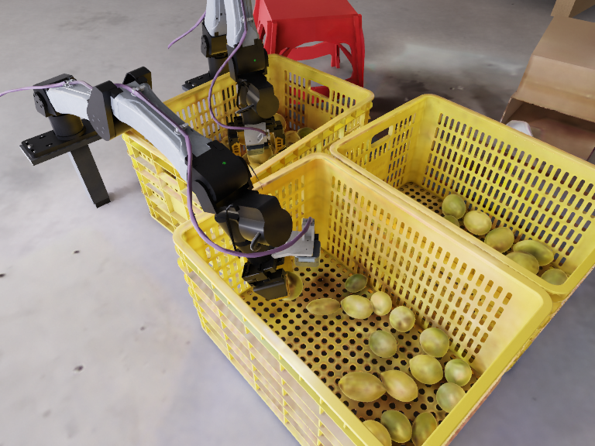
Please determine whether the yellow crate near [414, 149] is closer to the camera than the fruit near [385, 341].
No
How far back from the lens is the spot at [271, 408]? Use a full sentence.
In camera coordinates, the spot at [271, 408] has a depth of 75.4 cm.
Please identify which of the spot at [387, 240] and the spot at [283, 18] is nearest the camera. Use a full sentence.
In the comparison between the spot at [387, 240] and the spot at [283, 18], the closer to the camera is the spot at [387, 240].
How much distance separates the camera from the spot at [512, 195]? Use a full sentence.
From where the picture was taken, the spot at [512, 195] is about 97.7 cm away.
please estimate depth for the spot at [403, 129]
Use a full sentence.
The spot at [403, 129] appears at a camera distance of 102.1 cm.
